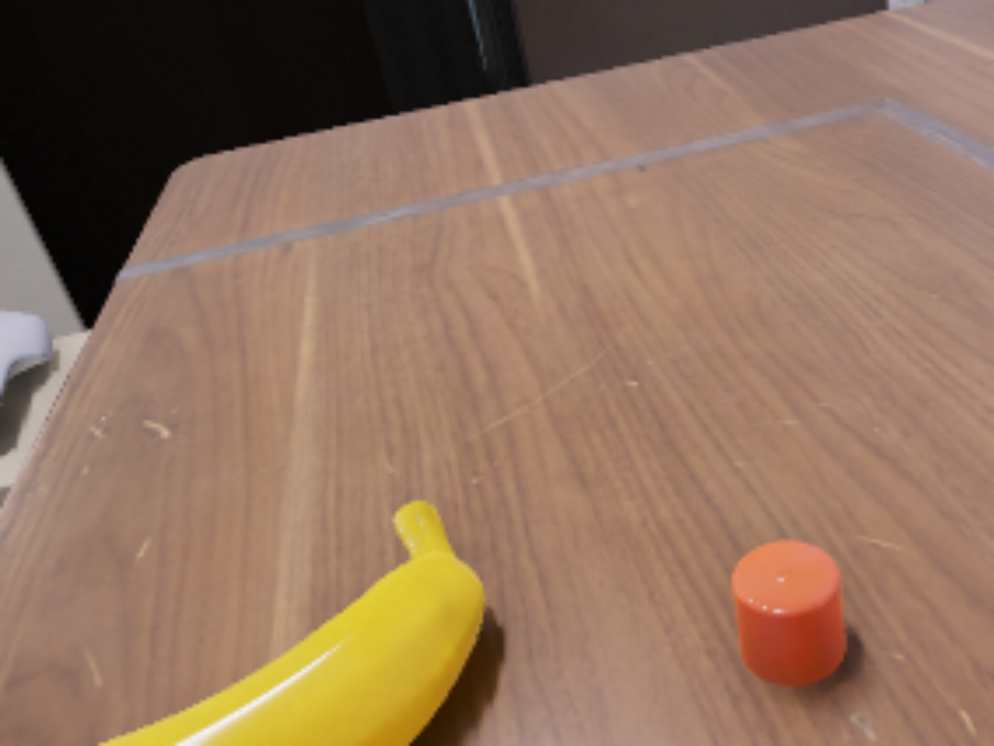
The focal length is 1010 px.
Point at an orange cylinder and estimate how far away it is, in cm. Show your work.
Location: (789, 628)
Opposite edges: (784, 543), (794, 685)
Size in pixels = sqrt((794 - 784)^2 + (685 - 543)^2) = 142 px
Real size: about 3.5 cm
Distance = focal length * real size / size in pixels = 1010 * 3.5 / 142 = 24.9 cm
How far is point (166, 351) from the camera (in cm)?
47.0
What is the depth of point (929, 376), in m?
0.359
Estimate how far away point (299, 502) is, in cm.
35.0
